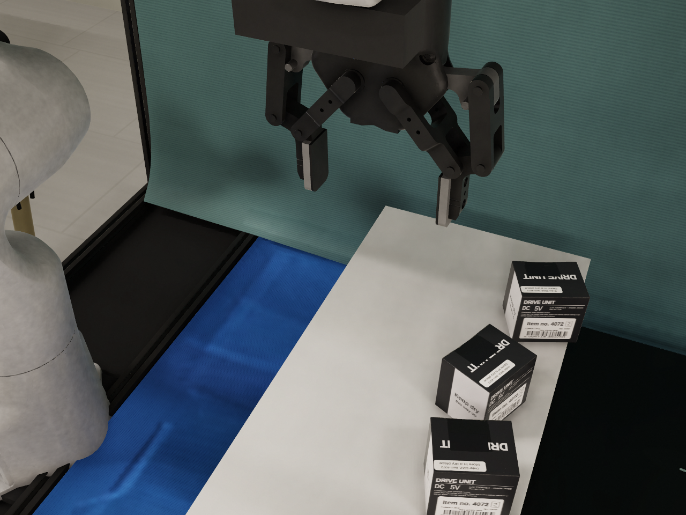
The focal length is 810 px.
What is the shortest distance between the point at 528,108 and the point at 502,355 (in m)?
0.35

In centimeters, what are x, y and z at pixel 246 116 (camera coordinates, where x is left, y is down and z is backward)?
(12.1, -17.8, -102.0)

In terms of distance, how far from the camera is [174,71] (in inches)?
40.31

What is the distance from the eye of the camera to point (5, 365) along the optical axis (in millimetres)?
704

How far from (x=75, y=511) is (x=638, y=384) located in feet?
1.85

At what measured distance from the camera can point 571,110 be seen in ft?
2.78

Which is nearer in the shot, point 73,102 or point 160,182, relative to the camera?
point 73,102

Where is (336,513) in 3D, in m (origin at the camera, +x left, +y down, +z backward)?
(0.005, 0.180, -0.569)

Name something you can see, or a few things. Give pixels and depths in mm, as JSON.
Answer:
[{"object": "black box", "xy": [546, 302], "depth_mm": 676}]

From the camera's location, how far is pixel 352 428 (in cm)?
62.7

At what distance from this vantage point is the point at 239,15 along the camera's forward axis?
39.2cm

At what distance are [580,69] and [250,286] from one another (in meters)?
0.47

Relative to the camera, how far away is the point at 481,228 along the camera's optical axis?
975mm

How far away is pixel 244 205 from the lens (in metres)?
1.08

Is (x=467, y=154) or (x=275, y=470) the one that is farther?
(x=275, y=470)

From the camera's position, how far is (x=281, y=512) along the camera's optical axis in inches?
22.37

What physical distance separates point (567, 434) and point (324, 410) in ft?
0.86

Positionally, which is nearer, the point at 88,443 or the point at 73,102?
the point at 73,102
